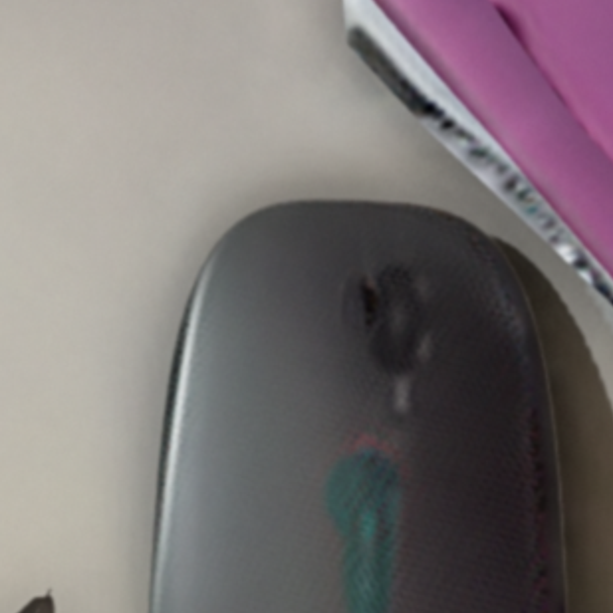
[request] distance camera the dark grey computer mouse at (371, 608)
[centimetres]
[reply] 16.1 cm
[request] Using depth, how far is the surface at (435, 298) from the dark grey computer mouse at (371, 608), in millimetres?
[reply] 43 mm
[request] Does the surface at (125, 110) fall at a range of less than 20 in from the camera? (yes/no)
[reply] yes
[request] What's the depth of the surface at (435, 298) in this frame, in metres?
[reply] 0.176 m
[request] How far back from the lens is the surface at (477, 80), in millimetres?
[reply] 170 mm
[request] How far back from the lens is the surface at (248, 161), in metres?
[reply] 0.197 m
